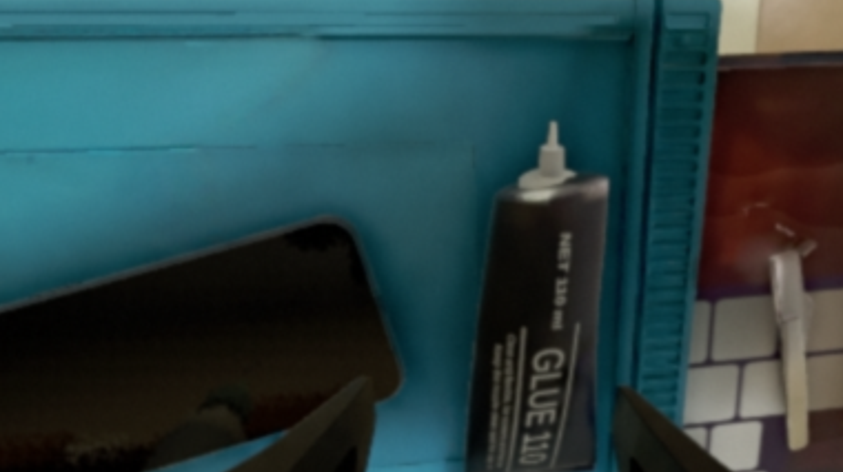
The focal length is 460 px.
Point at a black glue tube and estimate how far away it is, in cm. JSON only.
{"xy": [557, 242], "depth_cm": 13.8}
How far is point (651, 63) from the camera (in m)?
0.167
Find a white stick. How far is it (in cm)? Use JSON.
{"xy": [788, 275], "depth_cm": 19.1}
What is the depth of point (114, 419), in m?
0.168
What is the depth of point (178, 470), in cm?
18.6
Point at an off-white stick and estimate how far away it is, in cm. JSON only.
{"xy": [793, 411], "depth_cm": 20.8}
